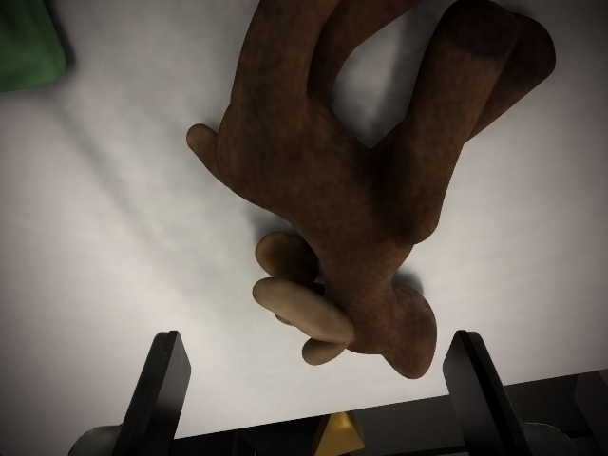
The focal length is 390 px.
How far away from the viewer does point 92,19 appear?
159 millimetres

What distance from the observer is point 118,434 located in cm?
9.5

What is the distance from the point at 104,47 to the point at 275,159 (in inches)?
3.63

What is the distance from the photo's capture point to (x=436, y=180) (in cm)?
14.8

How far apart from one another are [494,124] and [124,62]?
0.565ft

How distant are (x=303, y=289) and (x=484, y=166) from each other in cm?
11.3

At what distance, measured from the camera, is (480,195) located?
0.695 ft

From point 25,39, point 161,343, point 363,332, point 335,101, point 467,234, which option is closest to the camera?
point 161,343

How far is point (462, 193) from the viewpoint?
0.21 m

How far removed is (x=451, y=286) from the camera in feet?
0.84

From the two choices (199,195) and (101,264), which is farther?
(101,264)

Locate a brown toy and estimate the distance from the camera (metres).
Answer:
(388, 182), 0.157 metres

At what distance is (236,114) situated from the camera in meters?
0.14

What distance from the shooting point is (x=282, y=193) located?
154mm

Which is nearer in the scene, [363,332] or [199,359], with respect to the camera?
[363,332]

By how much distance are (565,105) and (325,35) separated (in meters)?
0.12

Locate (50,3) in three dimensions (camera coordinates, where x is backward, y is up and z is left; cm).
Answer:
(-15.5, 9.0, 10.1)

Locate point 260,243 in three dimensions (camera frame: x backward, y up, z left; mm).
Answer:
(-218, -9, 24)
